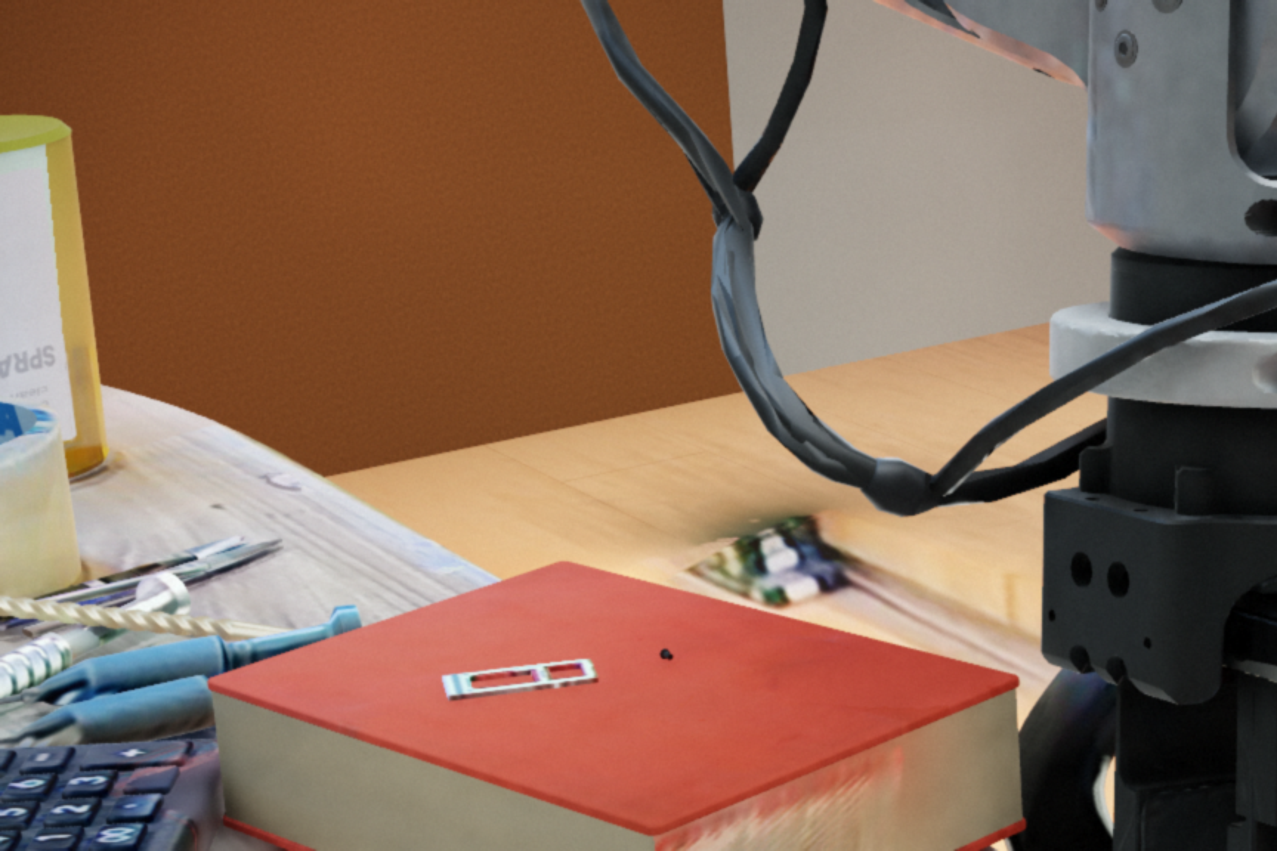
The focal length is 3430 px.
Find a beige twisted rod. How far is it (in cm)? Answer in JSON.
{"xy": [16, 606], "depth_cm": 96.6}
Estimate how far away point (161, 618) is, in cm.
96.6
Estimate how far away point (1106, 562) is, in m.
0.539
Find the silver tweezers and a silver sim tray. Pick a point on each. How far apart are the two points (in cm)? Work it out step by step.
Silver tweezers: at (218, 565), depth ≈ 104.4 cm
Silver sim tray: at (457, 686), depth ≈ 81.1 cm
Difference across the image ≈ 9.5 cm
Depth difference = 104.4 − 81.1 = 23.3 cm
Total distance = √(difference across the image² + depth difference²) = √(9.5² + 23.3²) = 25.2 cm
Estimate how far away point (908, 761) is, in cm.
77.4
